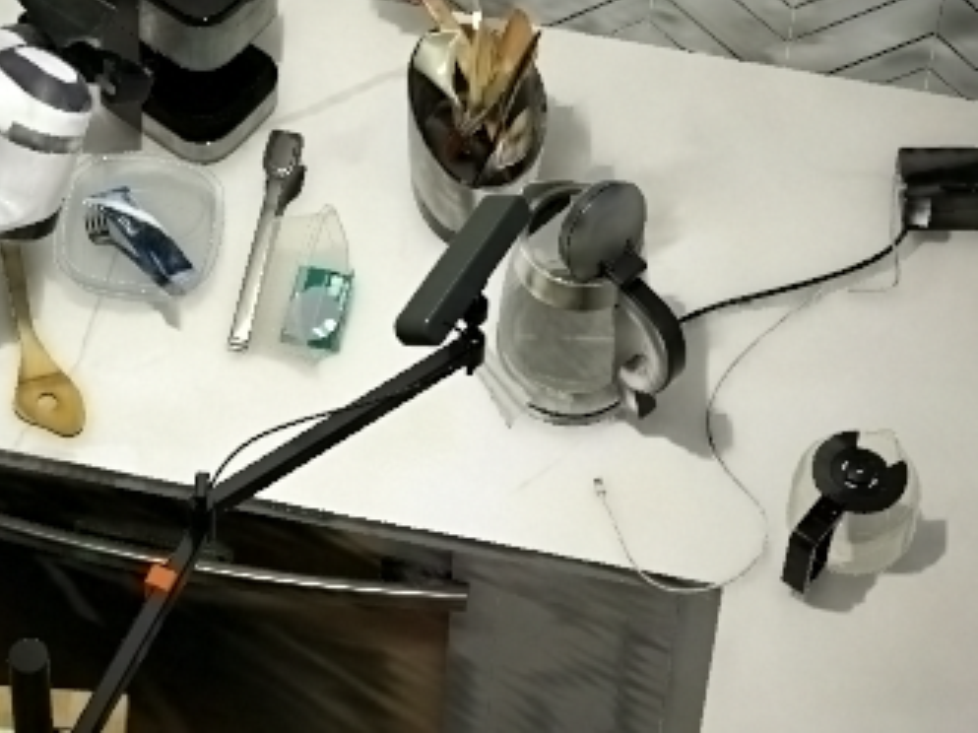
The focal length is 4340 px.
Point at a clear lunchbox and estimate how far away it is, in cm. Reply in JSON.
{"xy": [96, 267], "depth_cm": 446.0}
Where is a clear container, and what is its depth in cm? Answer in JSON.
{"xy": [302, 234], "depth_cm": 436.1}
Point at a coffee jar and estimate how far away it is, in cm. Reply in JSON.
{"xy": [846, 486], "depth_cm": 418.6}
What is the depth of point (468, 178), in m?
4.52
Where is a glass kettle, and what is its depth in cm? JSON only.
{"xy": [565, 359], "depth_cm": 424.8}
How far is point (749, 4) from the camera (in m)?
4.54
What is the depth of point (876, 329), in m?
4.41
